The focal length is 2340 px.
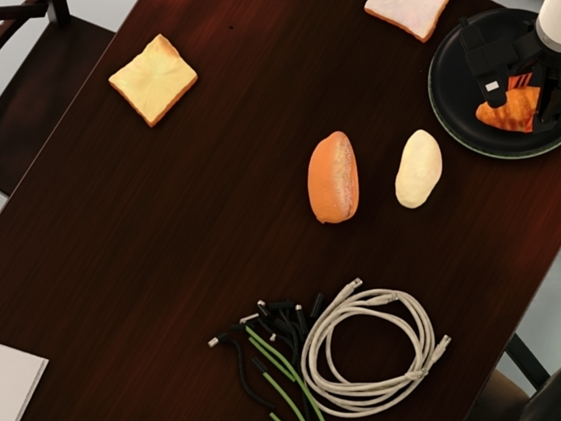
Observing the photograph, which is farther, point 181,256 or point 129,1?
point 129,1

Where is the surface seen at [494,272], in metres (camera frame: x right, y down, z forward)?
(0.331, 0.095, 3.614)

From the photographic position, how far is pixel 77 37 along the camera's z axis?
4.189 meters

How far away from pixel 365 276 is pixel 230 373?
10.22 inches

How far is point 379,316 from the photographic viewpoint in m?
3.596

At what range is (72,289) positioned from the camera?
363.9 cm

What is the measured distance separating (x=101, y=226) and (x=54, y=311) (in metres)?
0.157

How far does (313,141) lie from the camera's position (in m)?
3.714

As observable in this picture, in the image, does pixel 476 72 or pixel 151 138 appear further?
pixel 151 138

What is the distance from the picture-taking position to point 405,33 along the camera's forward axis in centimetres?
377.9

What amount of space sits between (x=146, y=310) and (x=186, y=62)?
427 mm

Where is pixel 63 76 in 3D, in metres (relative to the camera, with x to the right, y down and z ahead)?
(-0.385, -0.237, 4.161)

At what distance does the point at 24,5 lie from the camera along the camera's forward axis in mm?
4066

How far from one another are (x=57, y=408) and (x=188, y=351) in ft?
0.713

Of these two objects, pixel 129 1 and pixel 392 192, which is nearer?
pixel 392 192

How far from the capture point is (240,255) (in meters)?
3.647

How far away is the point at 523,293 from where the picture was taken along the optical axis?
141.66 inches
